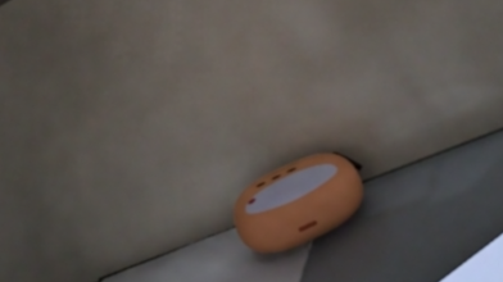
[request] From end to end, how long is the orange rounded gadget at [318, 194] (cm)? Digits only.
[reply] 6.9
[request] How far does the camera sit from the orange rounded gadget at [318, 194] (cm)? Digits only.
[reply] 38.8
